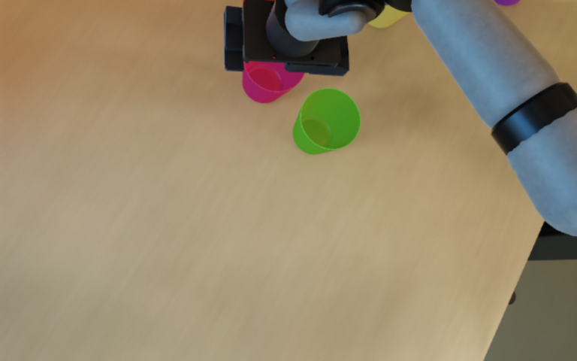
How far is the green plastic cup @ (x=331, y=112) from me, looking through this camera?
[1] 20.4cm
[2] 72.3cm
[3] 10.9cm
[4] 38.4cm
[2] 72.3cm
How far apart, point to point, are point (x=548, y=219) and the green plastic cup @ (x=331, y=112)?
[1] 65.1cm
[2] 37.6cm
[2] 37.6cm
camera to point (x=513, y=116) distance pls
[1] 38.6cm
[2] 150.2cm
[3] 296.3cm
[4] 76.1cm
[1] 38.6cm
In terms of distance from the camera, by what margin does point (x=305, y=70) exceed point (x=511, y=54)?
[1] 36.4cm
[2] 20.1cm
[2] 20.1cm
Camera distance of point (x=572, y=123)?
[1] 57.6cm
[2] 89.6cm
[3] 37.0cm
[3] 37.0cm
